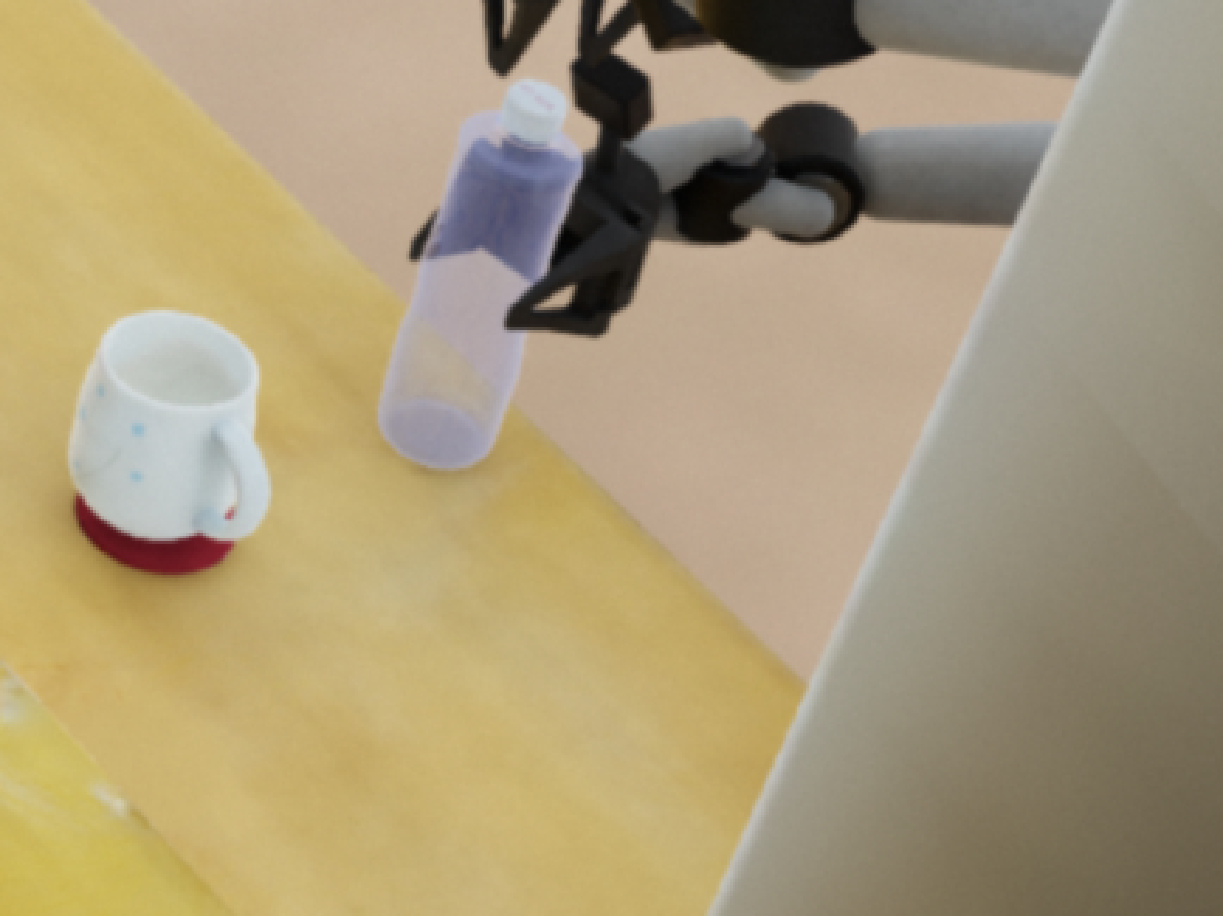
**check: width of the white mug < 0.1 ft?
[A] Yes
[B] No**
[B]

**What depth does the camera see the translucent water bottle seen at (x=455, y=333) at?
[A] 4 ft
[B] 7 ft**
[B]

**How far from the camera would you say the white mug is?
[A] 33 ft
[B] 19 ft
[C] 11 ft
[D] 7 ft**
[D]

